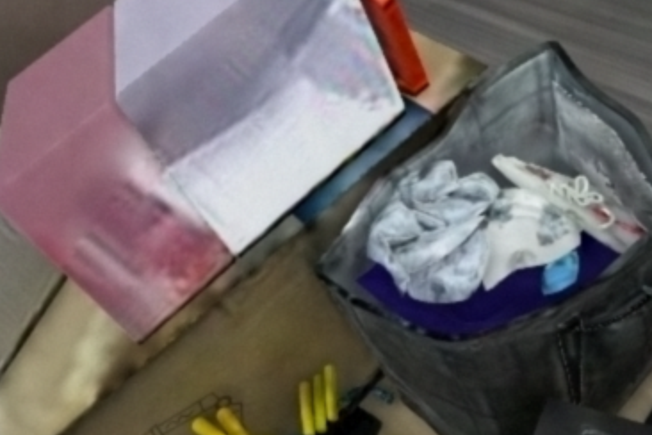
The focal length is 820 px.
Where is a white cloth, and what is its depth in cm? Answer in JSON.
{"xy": [510, 238], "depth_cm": 94.0}
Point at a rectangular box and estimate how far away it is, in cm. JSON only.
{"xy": [255, 66], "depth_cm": 88.0}
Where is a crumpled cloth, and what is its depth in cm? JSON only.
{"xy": [453, 252], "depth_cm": 94.2}
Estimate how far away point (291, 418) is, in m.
1.160
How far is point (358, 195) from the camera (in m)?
1.028
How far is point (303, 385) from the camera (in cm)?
109.0
